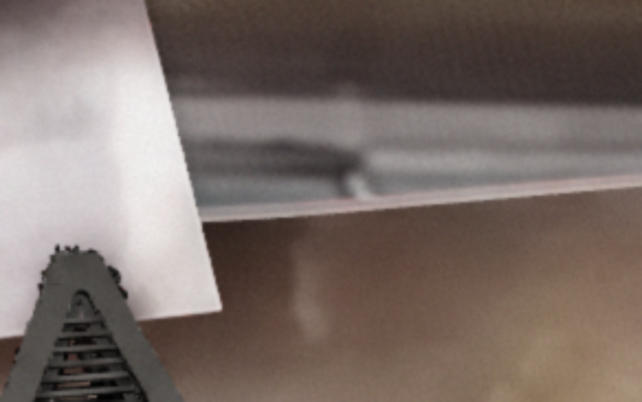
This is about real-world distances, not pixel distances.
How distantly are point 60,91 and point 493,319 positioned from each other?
0.52 meters

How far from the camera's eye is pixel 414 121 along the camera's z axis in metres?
0.42

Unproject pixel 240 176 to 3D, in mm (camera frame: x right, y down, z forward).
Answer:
(-30, -9, 401)

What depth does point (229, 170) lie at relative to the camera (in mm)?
400

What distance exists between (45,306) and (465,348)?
1.726 feet

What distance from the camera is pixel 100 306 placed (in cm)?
34.7

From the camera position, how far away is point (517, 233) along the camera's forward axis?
854mm

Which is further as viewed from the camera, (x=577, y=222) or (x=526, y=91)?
(x=577, y=222)

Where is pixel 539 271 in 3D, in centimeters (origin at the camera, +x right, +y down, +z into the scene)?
(17.1, 5.5, 85.2)

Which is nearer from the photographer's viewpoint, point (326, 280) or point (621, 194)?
point (326, 280)

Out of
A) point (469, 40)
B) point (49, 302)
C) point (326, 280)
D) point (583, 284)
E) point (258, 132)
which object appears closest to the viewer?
point (49, 302)

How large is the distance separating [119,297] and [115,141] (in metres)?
0.06

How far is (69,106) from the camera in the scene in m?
0.38

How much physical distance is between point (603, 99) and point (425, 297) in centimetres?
39.7

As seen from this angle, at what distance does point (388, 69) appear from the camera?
0.42 meters

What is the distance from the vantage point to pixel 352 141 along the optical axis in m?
0.41

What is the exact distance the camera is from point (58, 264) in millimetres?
352
